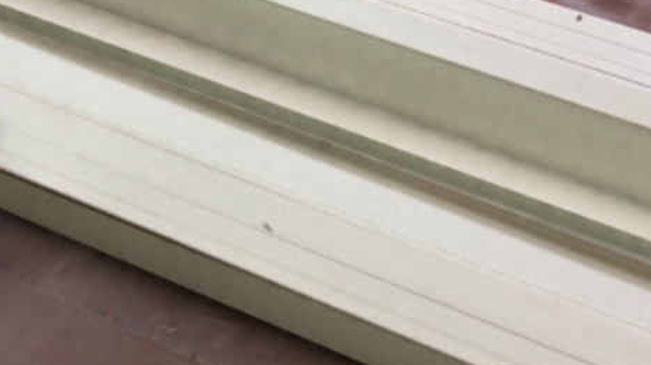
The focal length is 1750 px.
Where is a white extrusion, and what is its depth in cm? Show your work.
Location: (376, 69)
Opposite edges: (422, 123), (455, 30)
Apparent size = √((455 − 422)² + (123 − 30)²) = 99 px
True size ≈ 7.4 cm
Distance = focal length × true size / apparent size = 1750 × 7.4 / 99 = 130.8 cm
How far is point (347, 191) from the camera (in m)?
1.229
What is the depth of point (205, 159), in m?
1.258
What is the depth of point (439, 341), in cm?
110.0
